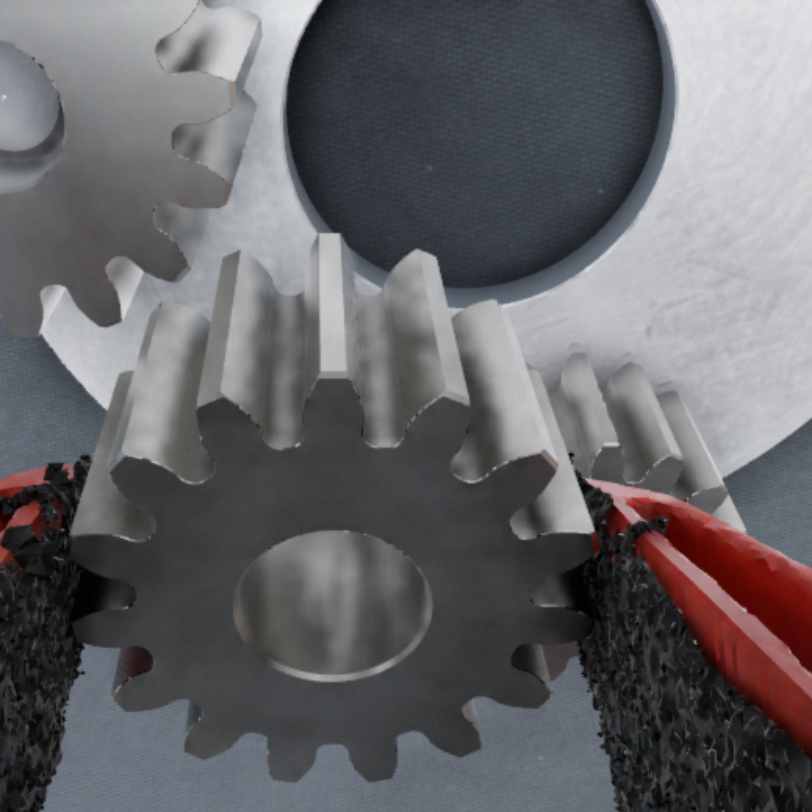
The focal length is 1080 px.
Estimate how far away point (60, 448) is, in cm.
17.9
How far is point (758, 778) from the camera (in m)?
0.05
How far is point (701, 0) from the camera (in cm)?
13.0
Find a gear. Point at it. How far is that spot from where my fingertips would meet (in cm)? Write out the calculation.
Where the fingertips would meet: pixel (332, 552), depth: about 10.4 cm
Gear: pixel (426, 495), depth: about 7.8 cm
Ahead = object depth - fingertip depth = 7.8 - 10.4 = -2.6 cm
Right of the fingertips: about 0.7 cm
Down from the fingertips: about -0.5 cm
Straight-line distance = sqrt(ahead^2 + right^2 + down^2) = sqrt((-2.6)^2 + 0.7^2 + (-0.5)^2) = 2.7 cm
